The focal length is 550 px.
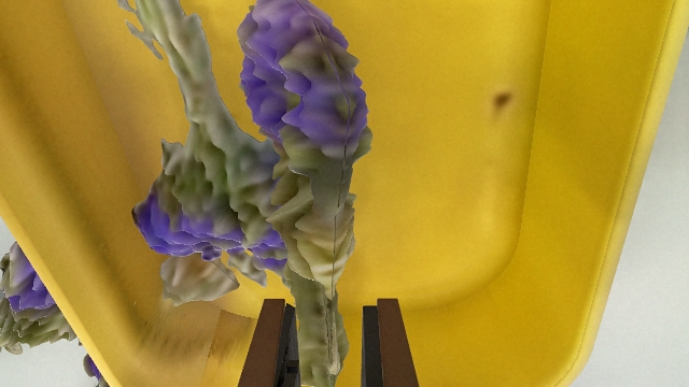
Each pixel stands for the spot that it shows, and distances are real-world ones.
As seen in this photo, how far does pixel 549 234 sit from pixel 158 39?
138 millimetres

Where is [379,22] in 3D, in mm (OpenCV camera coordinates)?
(11, -52, 169)

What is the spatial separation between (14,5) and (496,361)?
19.7 cm

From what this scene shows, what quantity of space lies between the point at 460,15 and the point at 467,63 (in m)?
0.02

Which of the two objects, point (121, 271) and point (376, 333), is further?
point (121, 271)

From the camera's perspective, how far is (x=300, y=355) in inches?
7.95

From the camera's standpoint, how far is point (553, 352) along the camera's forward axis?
193mm

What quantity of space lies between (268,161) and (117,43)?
5.9cm

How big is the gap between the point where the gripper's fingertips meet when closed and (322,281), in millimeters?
61

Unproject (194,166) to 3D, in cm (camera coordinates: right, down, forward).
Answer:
(-4.8, -0.9, 17.6)

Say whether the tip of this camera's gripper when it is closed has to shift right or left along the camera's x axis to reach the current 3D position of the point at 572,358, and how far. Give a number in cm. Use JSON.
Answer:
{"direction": "right", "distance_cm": 7.8}

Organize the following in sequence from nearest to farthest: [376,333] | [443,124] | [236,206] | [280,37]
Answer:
[376,333] → [280,37] → [236,206] → [443,124]

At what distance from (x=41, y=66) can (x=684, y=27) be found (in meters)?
0.16

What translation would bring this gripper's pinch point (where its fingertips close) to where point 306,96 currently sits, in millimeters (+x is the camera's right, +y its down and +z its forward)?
(-7, -58, 21)

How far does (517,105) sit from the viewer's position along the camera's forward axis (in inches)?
7.33

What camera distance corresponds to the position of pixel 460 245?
0.23 metres

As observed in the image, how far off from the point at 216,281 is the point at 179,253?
23 millimetres

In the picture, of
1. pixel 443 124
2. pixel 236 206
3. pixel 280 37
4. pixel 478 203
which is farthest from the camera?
pixel 478 203

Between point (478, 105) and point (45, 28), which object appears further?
point (478, 105)

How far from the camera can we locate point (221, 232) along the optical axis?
0.551 ft

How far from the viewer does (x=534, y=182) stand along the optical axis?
193 millimetres

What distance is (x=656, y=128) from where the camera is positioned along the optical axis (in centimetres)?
12.5

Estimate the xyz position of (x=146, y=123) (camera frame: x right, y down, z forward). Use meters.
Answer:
(-0.068, -0.024, 0.191)

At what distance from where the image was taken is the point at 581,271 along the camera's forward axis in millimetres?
167

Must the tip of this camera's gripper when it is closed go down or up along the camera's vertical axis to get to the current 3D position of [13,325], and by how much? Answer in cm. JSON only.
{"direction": "down", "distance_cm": 2.1}

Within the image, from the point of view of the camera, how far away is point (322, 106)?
0.14 metres

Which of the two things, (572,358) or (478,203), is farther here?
(478,203)
